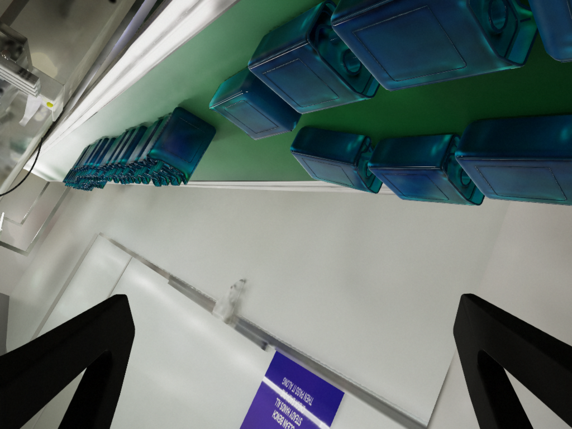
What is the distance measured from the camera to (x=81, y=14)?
3.620 feet

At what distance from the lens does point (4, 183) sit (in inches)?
45.15

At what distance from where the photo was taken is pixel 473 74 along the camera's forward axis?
0.31 metres

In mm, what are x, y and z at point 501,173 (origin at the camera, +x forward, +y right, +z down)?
(416, 214, -41)

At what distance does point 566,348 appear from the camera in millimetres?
78

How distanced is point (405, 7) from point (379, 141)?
28.3 centimetres

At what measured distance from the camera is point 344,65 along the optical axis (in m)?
0.40

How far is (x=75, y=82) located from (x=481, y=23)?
1272 millimetres

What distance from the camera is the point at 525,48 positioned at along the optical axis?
11.63 inches

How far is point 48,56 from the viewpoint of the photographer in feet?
3.51

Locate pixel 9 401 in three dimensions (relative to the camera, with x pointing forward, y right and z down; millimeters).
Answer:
(68, -45, 30)

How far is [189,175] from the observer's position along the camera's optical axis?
798 mm

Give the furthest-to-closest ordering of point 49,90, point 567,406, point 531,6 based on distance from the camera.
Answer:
point 49,90 > point 531,6 > point 567,406

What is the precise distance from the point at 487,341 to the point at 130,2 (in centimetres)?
153.4

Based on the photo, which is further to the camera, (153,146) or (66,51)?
(66,51)

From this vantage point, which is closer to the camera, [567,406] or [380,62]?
[567,406]

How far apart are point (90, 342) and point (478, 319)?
0.296 ft
